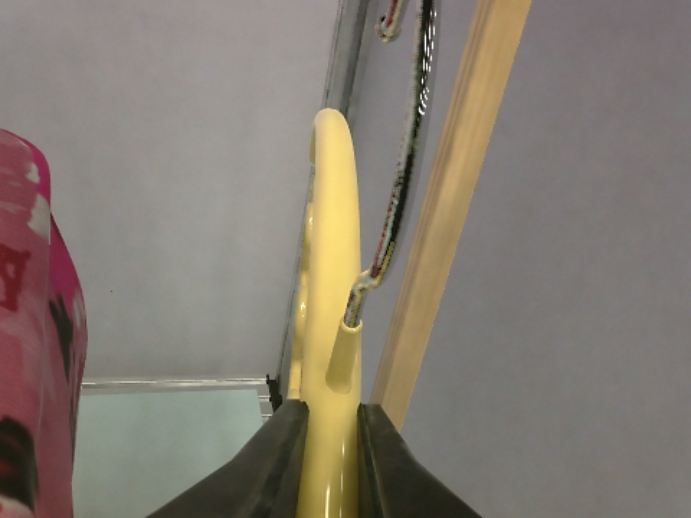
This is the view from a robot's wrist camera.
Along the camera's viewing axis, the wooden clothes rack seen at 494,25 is 22 cm out.
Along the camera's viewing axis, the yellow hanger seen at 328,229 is 17 cm out.
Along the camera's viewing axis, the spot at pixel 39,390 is 29 cm out.
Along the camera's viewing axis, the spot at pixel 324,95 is 67 cm out.
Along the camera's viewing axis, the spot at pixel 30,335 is 30 cm out.
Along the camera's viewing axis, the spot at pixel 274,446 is 11 cm out.
